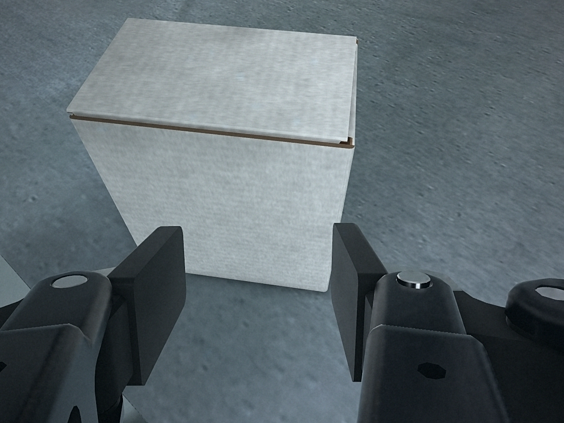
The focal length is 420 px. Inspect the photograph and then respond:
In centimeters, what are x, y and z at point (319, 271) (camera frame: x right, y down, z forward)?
(2.5, 4.0, 28.1)

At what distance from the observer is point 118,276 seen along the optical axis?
75 mm

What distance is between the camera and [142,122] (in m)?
0.199

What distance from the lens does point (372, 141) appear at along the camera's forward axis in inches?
15.62

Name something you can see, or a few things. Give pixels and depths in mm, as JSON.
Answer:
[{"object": "box", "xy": [280, 106], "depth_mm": 201}]

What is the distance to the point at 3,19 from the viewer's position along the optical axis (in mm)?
525

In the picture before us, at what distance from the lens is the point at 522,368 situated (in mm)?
58

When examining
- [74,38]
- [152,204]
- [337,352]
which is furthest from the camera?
[74,38]

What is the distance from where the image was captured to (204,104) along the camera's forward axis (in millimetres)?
202

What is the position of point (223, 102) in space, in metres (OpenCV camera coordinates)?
(-0.028, -0.052, 0.203)

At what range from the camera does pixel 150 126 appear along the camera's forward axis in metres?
0.197

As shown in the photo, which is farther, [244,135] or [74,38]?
[74,38]

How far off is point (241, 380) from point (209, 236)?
0.093 meters

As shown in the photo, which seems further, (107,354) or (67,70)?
(67,70)

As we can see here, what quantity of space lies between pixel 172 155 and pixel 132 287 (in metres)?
0.145

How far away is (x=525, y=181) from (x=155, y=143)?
31.7 centimetres

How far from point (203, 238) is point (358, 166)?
0.558ft

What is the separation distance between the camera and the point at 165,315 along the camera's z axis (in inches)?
3.72
